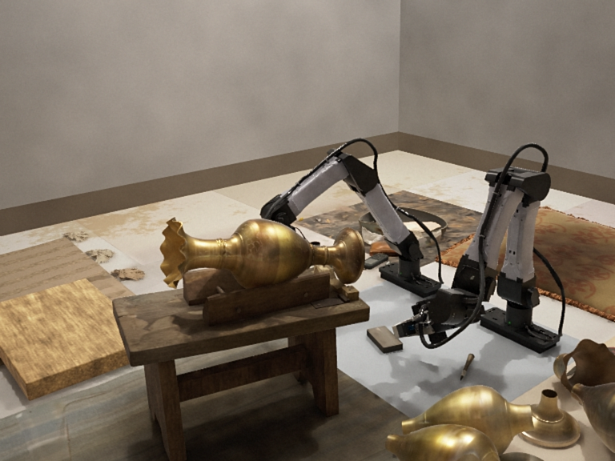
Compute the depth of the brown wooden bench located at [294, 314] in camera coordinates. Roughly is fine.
4 ft.
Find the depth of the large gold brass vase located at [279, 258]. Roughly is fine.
4 ft.
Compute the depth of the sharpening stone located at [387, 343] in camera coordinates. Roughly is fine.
5 ft.
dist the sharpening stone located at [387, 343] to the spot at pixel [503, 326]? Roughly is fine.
1 ft.
